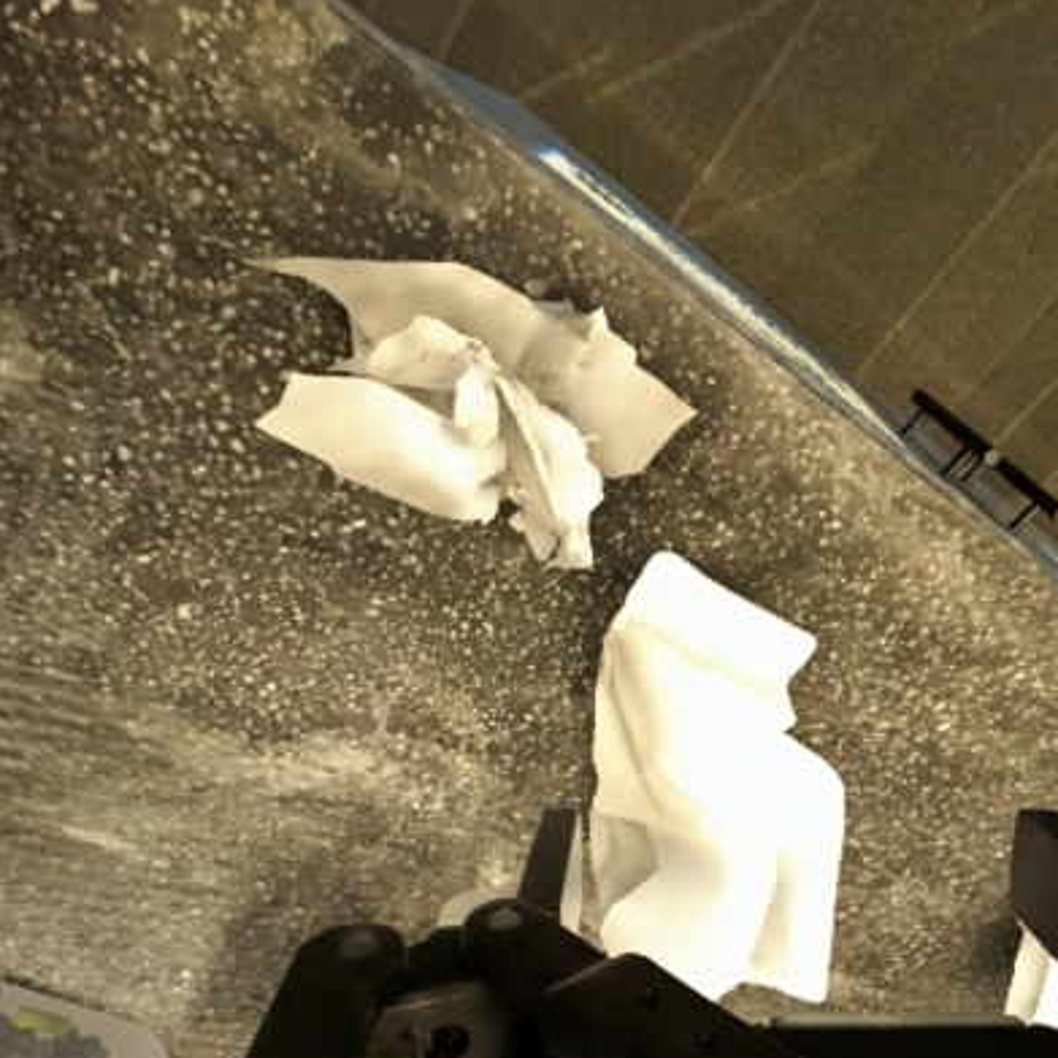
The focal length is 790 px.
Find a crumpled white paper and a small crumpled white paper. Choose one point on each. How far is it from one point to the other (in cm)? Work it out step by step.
Crumpled white paper: pixel (710, 899), depth ≈ 25.5 cm
Small crumpled white paper: pixel (472, 437), depth ≈ 17.4 cm
Gap across the image ≈ 14.0 cm
Depth gap = 25.5 - 17.4 = 8.1 cm
Distance = √(gap across the image² + depth gap²) = √(14.0² + 8.1²) = 16.2 cm
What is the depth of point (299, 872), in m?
0.33
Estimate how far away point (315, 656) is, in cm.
27.2
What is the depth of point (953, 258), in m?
1.00
